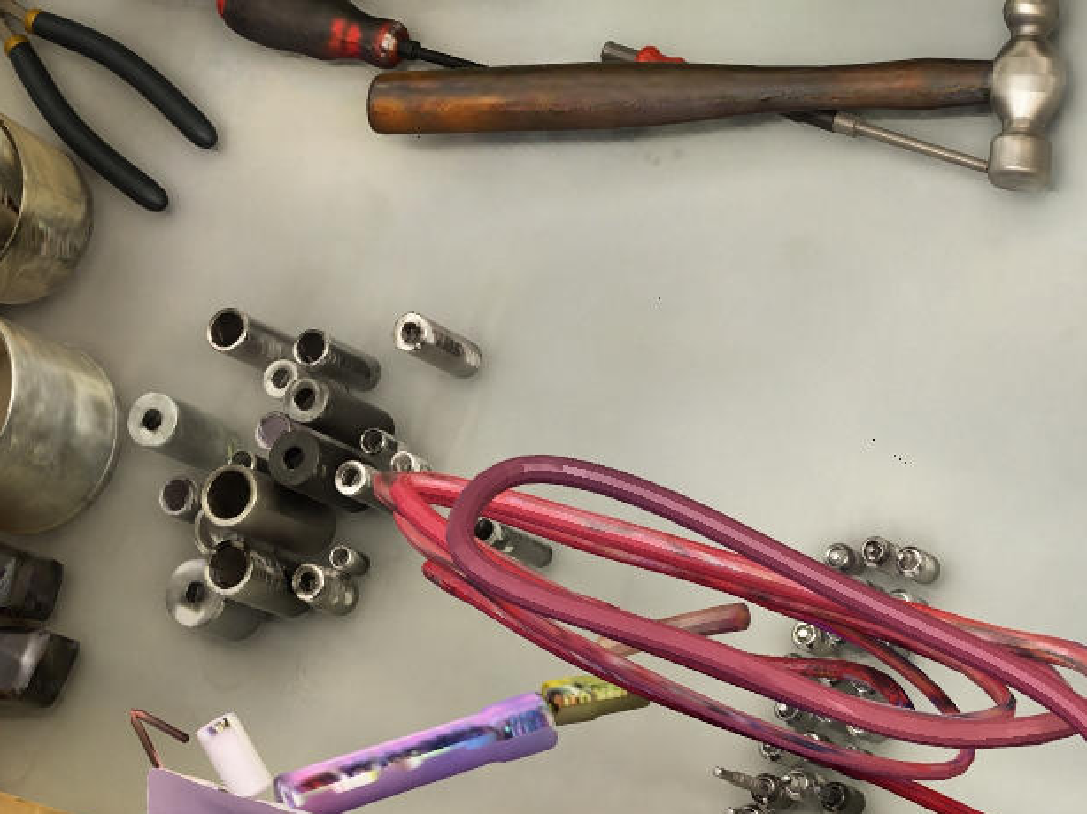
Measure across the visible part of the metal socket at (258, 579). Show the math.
Physical size ≈ 2.8 cm
Edges: (250, 604), (268, 550)
Size in the image = sqrt((268 - 250)^2 + (604 - 550)^2) = 57 px
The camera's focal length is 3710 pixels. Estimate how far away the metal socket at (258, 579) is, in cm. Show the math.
Distance from the camera = focal length * physical size / size in the image = 3710 * 2.8 / 57 = 182.2 cm
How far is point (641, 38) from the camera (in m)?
1.77
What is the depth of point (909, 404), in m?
1.68
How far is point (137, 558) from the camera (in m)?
1.83
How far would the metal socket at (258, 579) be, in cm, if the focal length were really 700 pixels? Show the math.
Distance from the camera = focal length * physical size / size in the image = 700 * 2.8 / 57 = 34.4 cm
